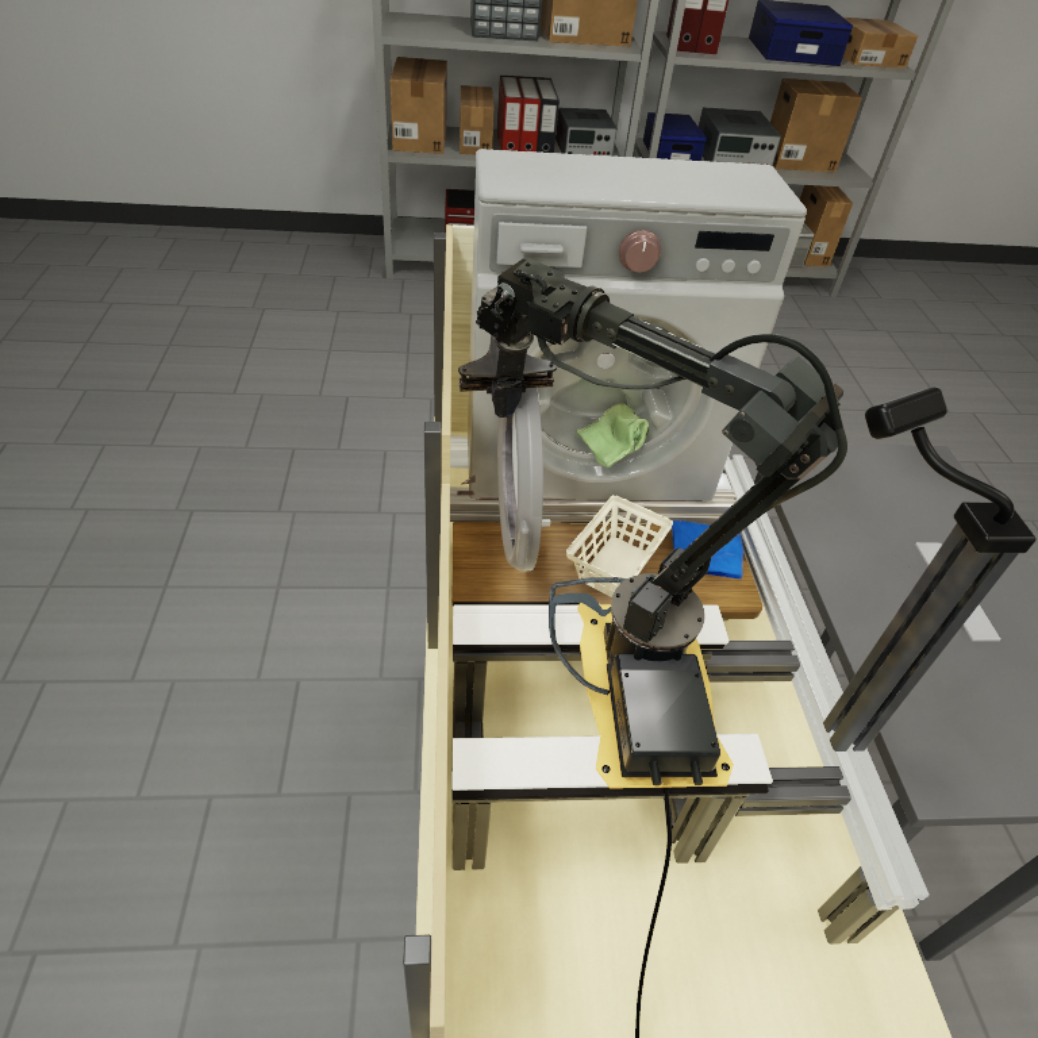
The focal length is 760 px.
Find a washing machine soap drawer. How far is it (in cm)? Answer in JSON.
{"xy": [564, 250], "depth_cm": 87.7}
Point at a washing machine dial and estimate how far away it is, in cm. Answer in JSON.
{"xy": [645, 250], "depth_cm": 86.8}
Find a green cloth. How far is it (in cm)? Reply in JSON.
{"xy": [611, 433], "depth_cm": 113.7}
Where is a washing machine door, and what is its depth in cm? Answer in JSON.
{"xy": [526, 475], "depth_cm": 79.6}
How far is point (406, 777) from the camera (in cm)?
176.4
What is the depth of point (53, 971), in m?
1.44
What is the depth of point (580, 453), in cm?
112.2
